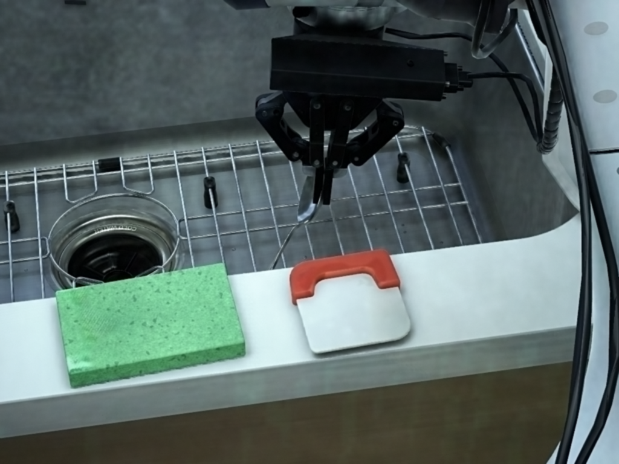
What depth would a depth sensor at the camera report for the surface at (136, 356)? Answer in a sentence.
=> Measured from the camera, the surface at (136, 356) is 1.04 m away.
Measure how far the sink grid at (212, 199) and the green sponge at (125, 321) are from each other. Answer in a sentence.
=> The sink grid at (212, 199) and the green sponge at (125, 321) are 0.43 m apart.
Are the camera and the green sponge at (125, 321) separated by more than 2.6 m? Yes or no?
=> No.
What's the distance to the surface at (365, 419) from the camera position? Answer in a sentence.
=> Looking through the camera, the surface at (365, 419) is about 1.14 m away.
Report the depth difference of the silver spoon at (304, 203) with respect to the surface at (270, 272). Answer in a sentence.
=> Behind the surface at (270, 272), at a greater camera distance, sits the silver spoon at (304, 203), by 0.29 m.
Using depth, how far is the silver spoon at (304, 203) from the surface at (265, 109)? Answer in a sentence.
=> The distance separating the silver spoon at (304, 203) and the surface at (265, 109) is roughly 0.11 m.
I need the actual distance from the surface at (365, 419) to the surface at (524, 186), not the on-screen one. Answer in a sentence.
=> The distance separating the surface at (365, 419) and the surface at (524, 186) is roughly 0.32 m.
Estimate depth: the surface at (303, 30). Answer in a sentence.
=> The distance between the lens and the surface at (303, 30) is 1.27 m.
